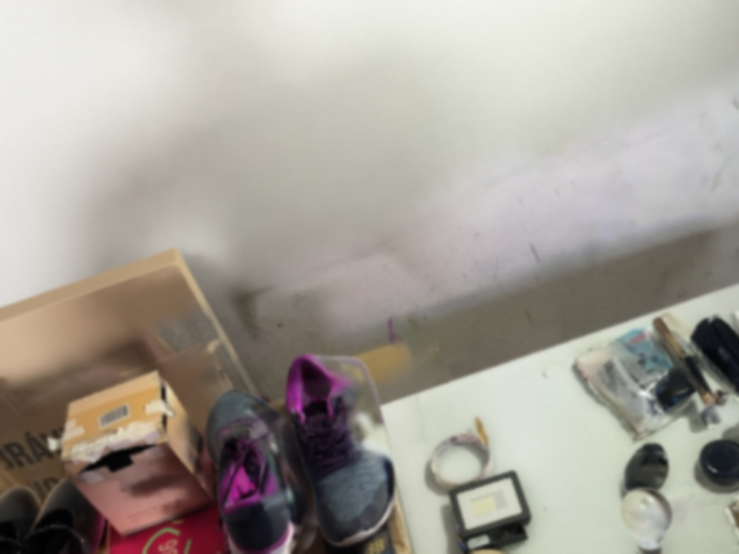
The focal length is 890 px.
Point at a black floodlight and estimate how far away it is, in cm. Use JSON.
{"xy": [491, 511], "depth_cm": 108.6}
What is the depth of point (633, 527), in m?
0.941
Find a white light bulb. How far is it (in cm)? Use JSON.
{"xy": [641, 513], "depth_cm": 93.4}
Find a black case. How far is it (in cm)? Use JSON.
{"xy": [715, 354], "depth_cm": 116.8}
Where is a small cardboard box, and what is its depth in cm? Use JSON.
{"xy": [140, 480], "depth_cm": 104.0}
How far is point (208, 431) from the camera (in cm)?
112.2
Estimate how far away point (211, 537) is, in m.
1.064
